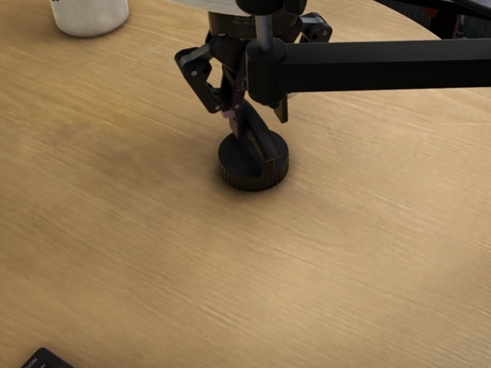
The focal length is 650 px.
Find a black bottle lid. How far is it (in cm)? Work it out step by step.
Pixel: (251, 173)
Edge pixels: (226, 136), (288, 168)
Span in the image = √((288 − 226)² + (168 − 136)²) = 70 px
Actual span ≈ 7.0 cm
Depth = focal length × actual span ÷ span in the image = 650 × 7.0 ÷ 70 = 65.0 cm
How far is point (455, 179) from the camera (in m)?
0.625
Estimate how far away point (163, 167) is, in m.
0.634
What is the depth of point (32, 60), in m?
0.762
